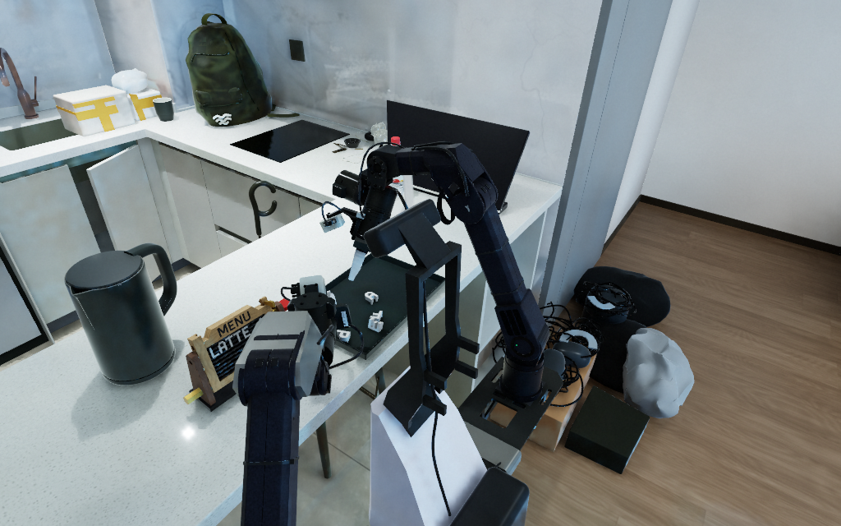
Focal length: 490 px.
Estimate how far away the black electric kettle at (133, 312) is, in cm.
96.1
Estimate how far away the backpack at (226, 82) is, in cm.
239.3
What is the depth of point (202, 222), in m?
2.35
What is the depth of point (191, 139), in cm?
213.0
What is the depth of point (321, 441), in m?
1.63
